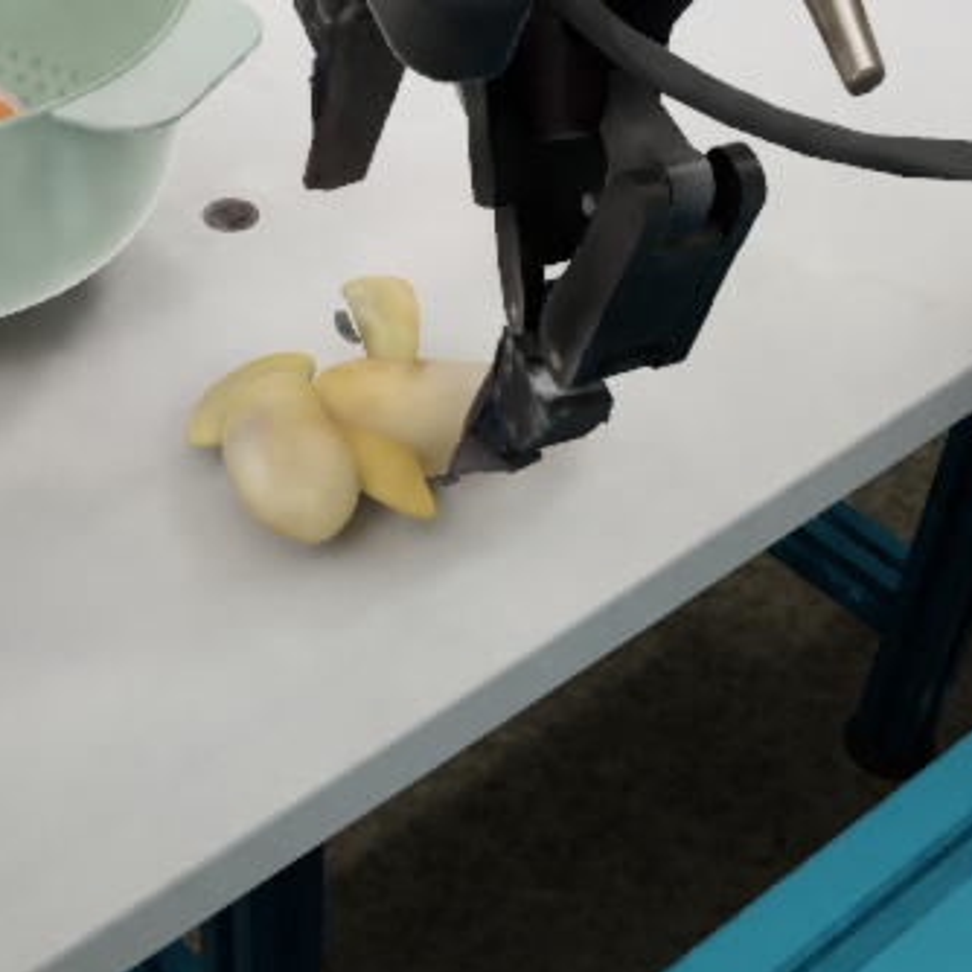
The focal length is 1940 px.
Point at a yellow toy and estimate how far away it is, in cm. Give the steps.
Location: (344, 414)
Edge pixels: (251, 514), (427, 358)
Size in the image = √((427 - 251)² + (514 - 358)²) = 235 px
Physical size ≈ 6.7 cm
Distance from the camera = focal length · physical size / size in the image = 1940 · 6.7 / 235 = 55.3 cm
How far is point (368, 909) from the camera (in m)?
1.34
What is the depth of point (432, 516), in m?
0.53
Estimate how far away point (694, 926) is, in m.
1.34
